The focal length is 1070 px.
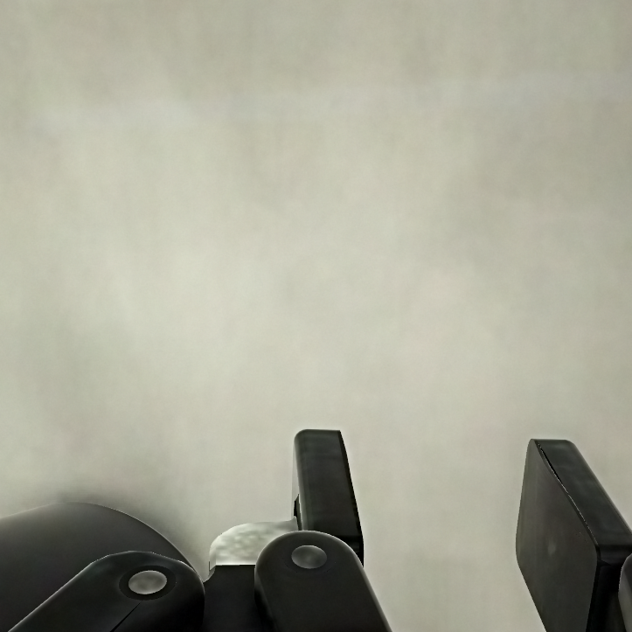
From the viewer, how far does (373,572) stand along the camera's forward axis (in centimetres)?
24.0

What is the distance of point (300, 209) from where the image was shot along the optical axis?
0.247m

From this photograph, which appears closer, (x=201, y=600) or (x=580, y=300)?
(x=201, y=600)

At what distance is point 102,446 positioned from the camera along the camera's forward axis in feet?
0.867

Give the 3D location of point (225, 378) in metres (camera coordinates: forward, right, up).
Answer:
(0.253, -0.022, -0.015)

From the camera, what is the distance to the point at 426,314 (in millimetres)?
237

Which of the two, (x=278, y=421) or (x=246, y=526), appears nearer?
(x=246, y=526)

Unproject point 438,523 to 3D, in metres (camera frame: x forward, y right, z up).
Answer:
(0.235, 0.027, -0.046)

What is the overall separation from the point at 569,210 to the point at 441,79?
0.040m

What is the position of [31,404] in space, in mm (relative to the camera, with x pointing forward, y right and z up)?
(271, -73, -23)

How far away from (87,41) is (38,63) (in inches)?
0.61

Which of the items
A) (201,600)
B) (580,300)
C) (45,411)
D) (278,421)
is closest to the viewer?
(201,600)

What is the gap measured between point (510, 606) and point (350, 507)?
10.3cm

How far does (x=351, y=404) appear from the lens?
0.242 m

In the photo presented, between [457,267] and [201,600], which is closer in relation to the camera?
[201,600]

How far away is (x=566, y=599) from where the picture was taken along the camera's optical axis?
0.146 meters

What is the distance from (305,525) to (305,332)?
11.1 cm

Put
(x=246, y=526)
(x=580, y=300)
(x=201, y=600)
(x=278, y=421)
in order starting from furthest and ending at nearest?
1. (x=278, y=421)
2. (x=580, y=300)
3. (x=246, y=526)
4. (x=201, y=600)

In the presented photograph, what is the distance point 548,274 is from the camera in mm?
228

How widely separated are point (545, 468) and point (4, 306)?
16.6 cm

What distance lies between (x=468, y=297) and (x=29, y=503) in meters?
0.125

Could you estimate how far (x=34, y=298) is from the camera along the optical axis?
27.1cm

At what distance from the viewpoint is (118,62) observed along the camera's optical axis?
26.4 cm
